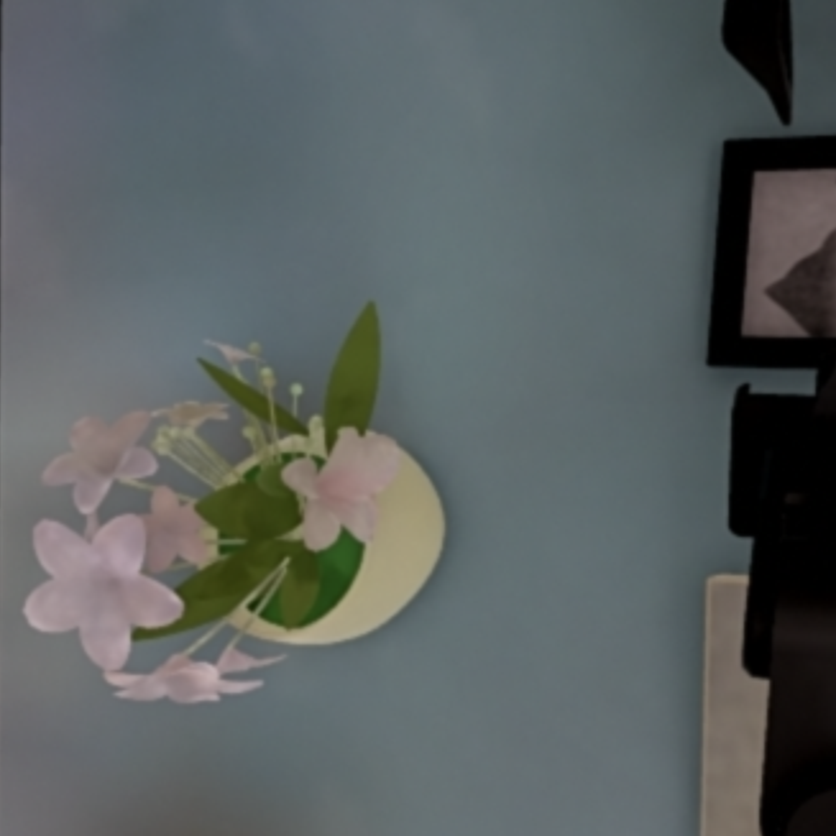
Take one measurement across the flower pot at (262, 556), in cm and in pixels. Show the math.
Physical size ≈ 18.1 cm
Edge pixels: (51, 572), (408, 456)
Size in pixels = √((408 − 51)² + (572 − 456)²) = 375 px
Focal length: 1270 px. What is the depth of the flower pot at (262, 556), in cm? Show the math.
Distance from the camera = focal length × physical size ÷ size in pixels = 1270 × 18.1 ÷ 375 = 61.3 cm
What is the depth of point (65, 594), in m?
0.612
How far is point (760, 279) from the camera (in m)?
0.629
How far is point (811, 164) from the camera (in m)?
0.613
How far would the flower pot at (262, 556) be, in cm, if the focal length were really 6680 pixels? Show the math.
Distance from the camera = focal length × physical size ÷ size in pixels = 6680 × 18.1 ÷ 375 = 322.4 cm
